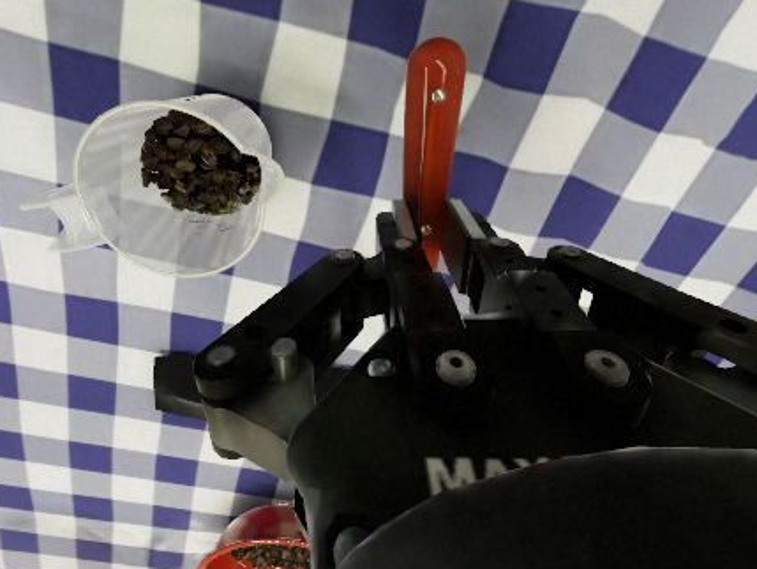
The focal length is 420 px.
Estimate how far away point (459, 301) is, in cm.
31.7
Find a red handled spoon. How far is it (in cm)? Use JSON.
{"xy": [433, 59], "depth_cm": 13.1}
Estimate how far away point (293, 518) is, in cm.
40.1
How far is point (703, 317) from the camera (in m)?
0.093
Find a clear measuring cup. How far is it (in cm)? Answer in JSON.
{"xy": [103, 202], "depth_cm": 20.0}
